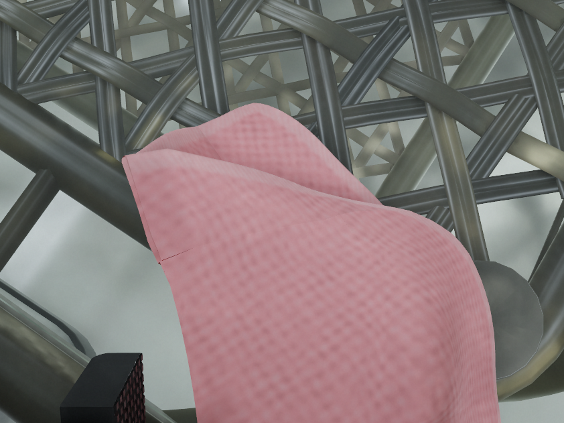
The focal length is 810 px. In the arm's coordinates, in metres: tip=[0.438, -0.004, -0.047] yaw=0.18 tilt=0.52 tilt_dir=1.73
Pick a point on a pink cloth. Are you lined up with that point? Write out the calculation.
Pink cloth: at (264, 212)
Going straight down, the gripper lands at: (356, 412)
Error right in the image ≈ -0.017 m
Error up in the image ≈ 0.040 m
Image right, in the arm's axes = (cos(yaw), sin(yaw)) = (cos(0.18), sin(0.18)) = (0.984, 0.179)
Image up, in the arm's axes = (-sin(yaw), cos(yaw)) = (-0.179, 0.984)
Move = error right × image right + error up × image up = -0.017 × (0.984, 0.179) + 0.040 × (-0.179, 0.984) = (-0.024, 0.036) m
Goal = tip + move = (0.438, -0.004) + (-0.024, 0.036) = (0.414, 0.032) m
Length of the move = √((-0.024)² + 0.036²) = 0.043 m
Lined up (within 0.02 m)? 0.043 ≥ 0.02, so no
